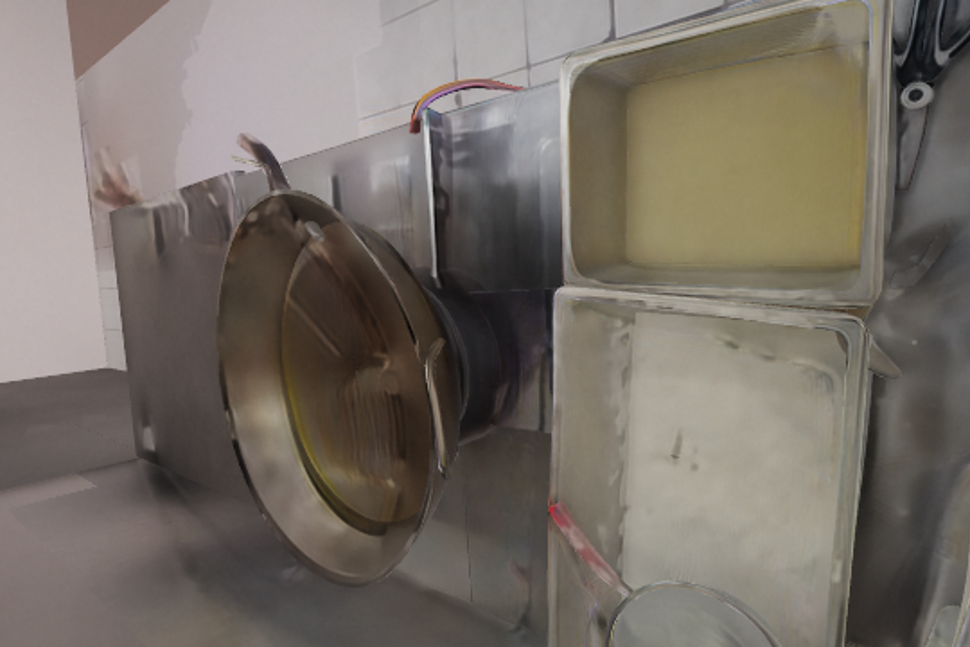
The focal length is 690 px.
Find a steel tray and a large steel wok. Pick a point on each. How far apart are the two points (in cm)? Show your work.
Steel tray: at (652, 128), depth ≈ 78.7 cm
Large steel wok: at (372, 462), depth ≈ 96.6 cm
Difference across the image ≈ 54.0 cm
Depth difference = 96.6 − 78.7 = 17.9 cm
Straight-line distance = √(difference across the image² + depth difference²) = √(54.0² + 17.9²) = 56.9 cm
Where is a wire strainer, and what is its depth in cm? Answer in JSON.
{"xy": [652, 622], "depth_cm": 78.4}
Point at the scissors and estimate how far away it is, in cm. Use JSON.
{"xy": [913, 110], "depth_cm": 64.2}
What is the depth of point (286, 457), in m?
1.108
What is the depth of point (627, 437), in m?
0.897
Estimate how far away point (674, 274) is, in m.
0.739
